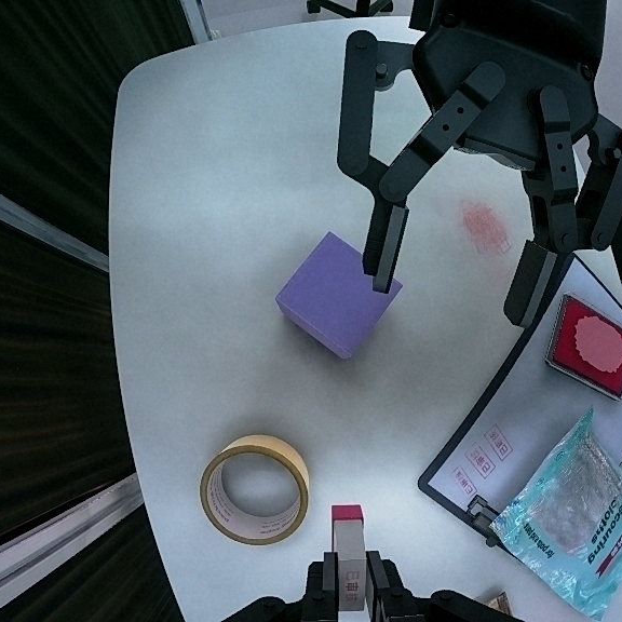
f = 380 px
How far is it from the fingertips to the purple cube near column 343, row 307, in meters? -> That's about 0.179 m.
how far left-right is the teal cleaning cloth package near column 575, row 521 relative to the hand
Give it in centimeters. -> Probably 24.2 cm to the right.
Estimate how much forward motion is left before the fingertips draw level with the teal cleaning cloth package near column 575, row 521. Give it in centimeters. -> 14.4 cm ahead.
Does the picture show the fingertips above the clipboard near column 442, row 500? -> No.
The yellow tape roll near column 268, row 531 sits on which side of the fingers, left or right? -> The answer is left.
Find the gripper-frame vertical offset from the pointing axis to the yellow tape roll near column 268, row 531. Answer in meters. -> The TCP, moving up or down in the gripper's frame to center on the yellow tape roll near column 268, row 531, needs to go 0.041 m down.
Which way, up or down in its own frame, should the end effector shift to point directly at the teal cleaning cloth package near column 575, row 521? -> The gripper should go down.
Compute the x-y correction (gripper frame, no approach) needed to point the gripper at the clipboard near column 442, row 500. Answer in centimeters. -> It's 9.7 cm to the right and 3.1 cm down in the gripper's frame.
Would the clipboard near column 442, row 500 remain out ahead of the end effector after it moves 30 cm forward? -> no
